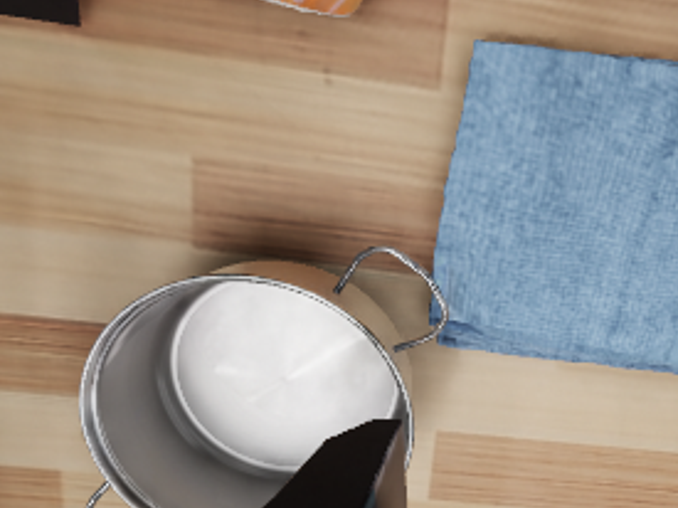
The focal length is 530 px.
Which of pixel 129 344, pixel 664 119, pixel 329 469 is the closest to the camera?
pixel 329 469

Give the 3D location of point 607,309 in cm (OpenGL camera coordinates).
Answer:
(9.0, -1.9, -15.9)

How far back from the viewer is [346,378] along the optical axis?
19.9 cm

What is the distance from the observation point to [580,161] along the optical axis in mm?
148

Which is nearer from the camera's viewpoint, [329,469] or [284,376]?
[329,469]

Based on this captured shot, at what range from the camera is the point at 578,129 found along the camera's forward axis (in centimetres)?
14.6

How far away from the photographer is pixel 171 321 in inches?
8.18

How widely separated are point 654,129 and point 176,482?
196 millimetres

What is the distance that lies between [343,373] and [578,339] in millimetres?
84

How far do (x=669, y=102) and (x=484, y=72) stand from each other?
57 mm

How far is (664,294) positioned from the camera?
5.98 inches

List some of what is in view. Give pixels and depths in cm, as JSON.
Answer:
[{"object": "blue cloth", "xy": [649, 198], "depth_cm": 14.5}, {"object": "silver metal pot", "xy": [181, 442], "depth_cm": 21.8}]

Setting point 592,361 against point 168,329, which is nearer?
point 592,361

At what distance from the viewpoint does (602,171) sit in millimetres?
147

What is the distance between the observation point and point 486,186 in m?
0.159

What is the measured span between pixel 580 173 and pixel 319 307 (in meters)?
0.099

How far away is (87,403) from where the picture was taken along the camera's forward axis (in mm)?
191

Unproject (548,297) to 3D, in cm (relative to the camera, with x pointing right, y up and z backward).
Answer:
(7.0, -1.5, -16.4)
